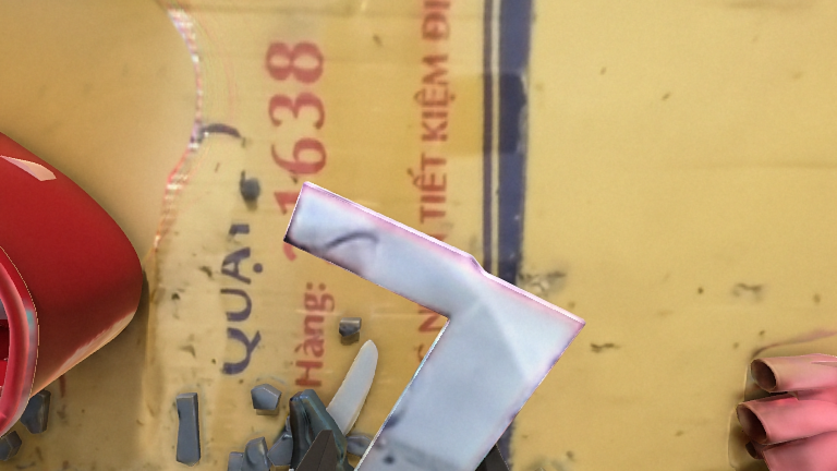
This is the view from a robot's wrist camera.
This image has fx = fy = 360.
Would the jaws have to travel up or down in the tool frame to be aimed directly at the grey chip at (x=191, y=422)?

down

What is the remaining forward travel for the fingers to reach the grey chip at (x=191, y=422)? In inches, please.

around 3.0 inches

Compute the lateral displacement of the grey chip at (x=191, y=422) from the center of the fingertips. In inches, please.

left: 5.5 inches

